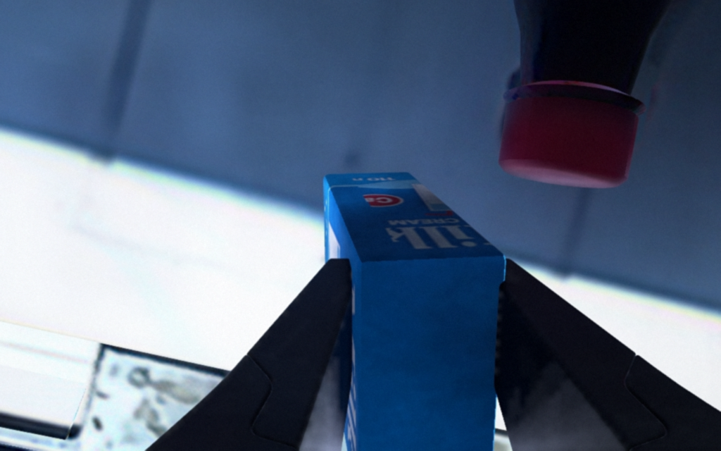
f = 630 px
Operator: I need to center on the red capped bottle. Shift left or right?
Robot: right
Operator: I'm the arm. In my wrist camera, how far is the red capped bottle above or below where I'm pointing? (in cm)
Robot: 3.1 up
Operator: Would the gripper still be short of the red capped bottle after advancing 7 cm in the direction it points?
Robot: no
